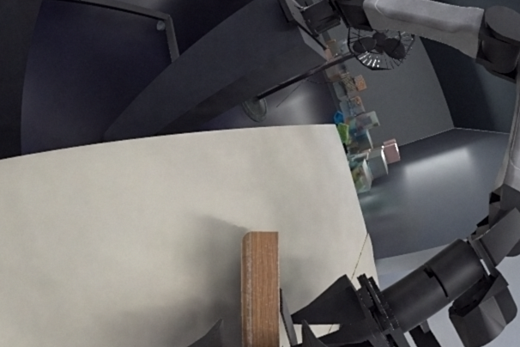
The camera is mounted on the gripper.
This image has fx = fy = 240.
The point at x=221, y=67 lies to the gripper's left.
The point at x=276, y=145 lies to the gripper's right.
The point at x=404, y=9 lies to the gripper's right.
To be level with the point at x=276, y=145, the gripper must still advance 9.0 in.
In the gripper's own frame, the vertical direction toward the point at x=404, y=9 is up.
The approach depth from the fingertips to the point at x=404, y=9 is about 3.0 in.
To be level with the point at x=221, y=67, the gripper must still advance 10.0 in.
